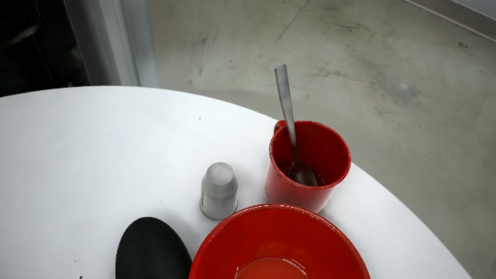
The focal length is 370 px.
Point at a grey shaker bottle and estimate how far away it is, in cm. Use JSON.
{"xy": [225, 198], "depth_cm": 38.0}
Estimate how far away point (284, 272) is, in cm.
37.6
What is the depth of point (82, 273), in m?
0.372
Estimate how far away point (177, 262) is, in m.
0.369
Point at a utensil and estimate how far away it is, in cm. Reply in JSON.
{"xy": [301, 173], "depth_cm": 43.5}
